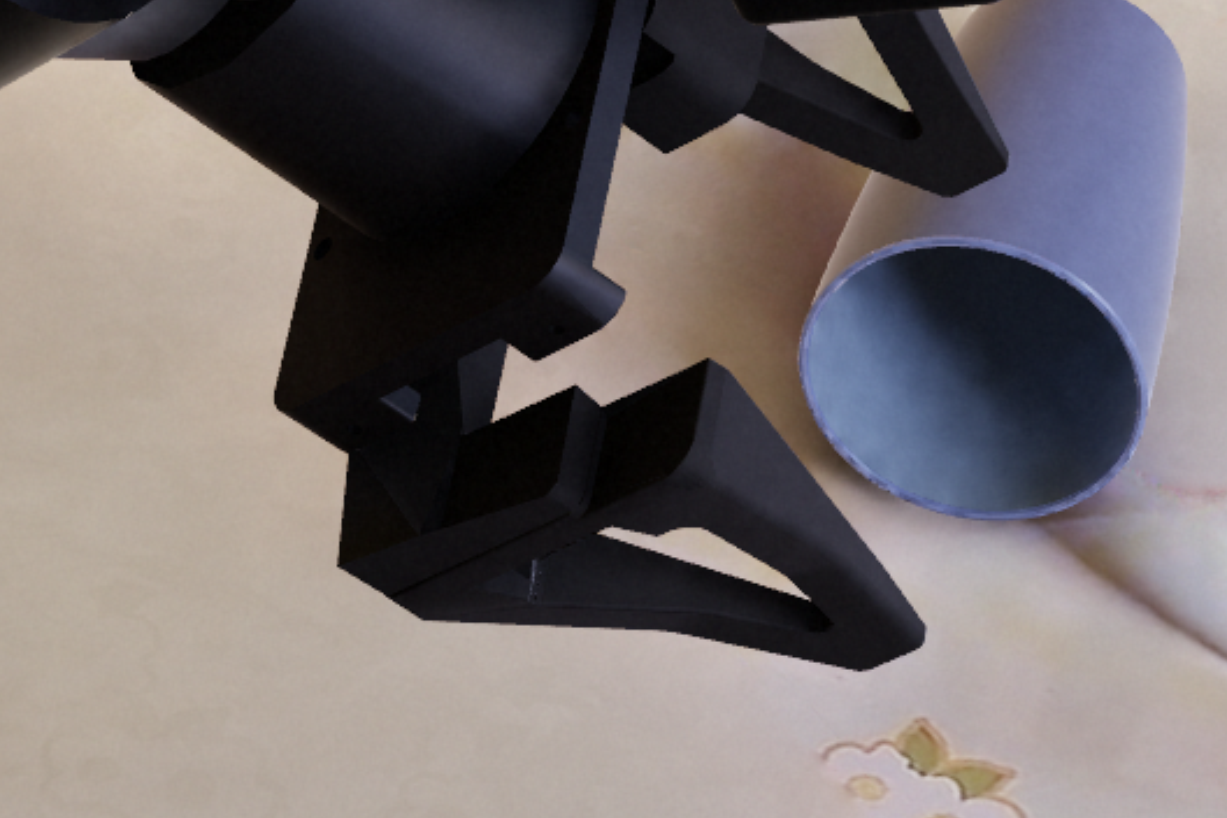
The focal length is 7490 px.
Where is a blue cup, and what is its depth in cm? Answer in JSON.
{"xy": [1025, 284], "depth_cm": 155.7}
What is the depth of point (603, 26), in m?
1.109
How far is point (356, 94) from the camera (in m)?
1.098
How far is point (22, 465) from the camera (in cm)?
151.9
